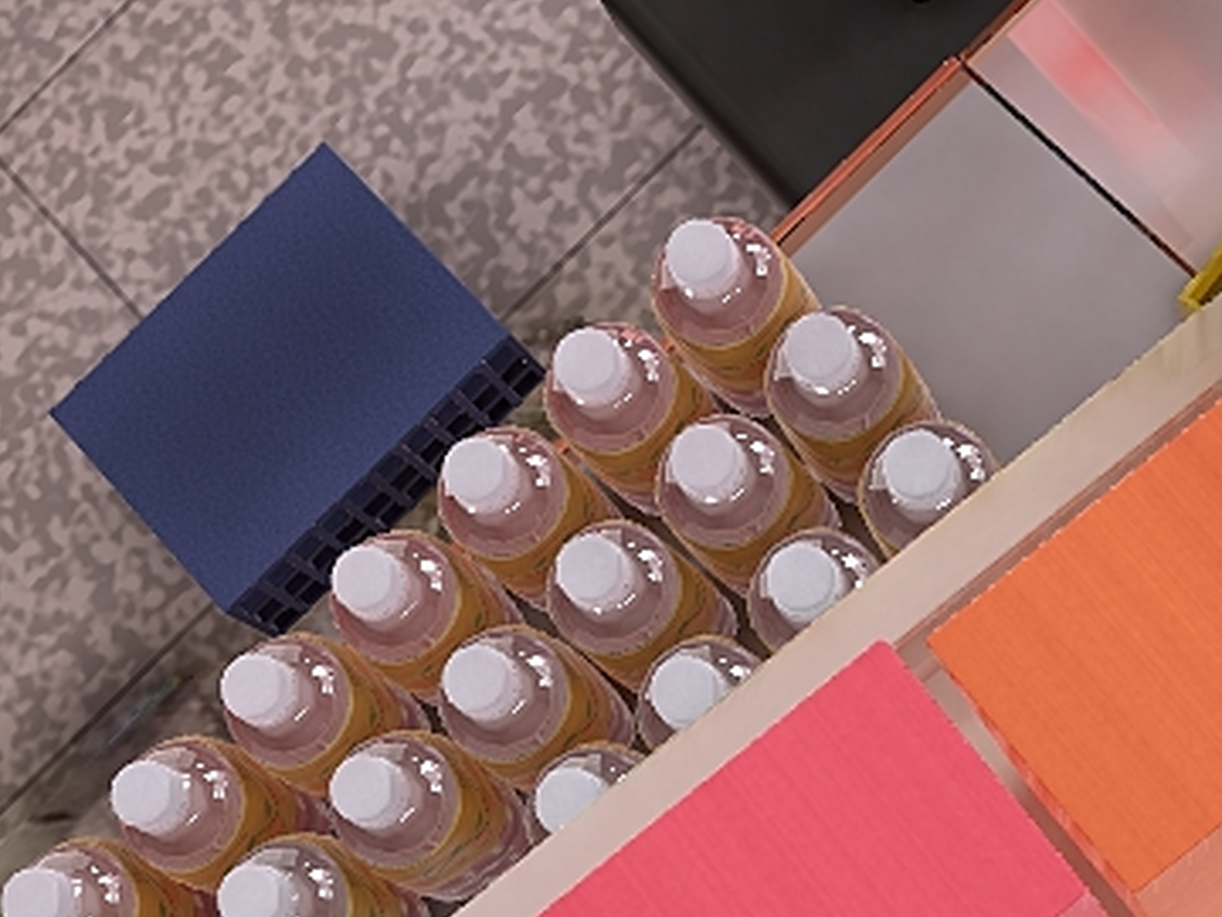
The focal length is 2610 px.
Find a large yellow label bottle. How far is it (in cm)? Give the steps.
Position in the image: (639, 606)
Endpoints: (589, 658), (682, 554)
Apparent span = √((682 - 589)² + (658 - 554)²) = 140 px
True span ≈ 7.1 cm
Depth = focal length × true span / apparent span = 2610 × 7.1 / 140 = 132.4 cm
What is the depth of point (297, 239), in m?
2.67
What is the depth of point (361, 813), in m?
1.29
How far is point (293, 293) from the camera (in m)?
2.66
